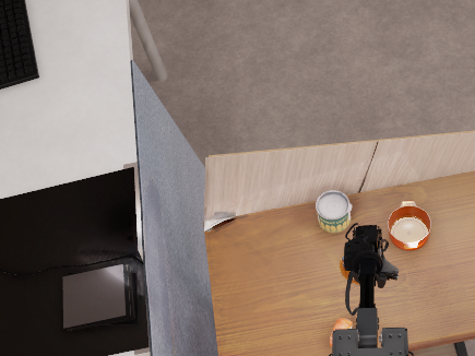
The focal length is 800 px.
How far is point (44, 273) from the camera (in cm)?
158.2
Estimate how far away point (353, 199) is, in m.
1.619
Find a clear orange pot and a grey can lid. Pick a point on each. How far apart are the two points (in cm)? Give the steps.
Clear orange pot: at (407, 237), depth ~ 156.6 cm
Grey can lid: at (328, 206), depth ~ 155.8 cm
Gap across the image ~ 16.7 cm
Depth gap = 156.6 - 155.8 = 0.8 cm
Distance = sqrt(gap across the image**2 + depth gap**2) = sqrt(16.7**2 + 0.8**2) = 16.7 cm
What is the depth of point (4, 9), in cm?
191.0
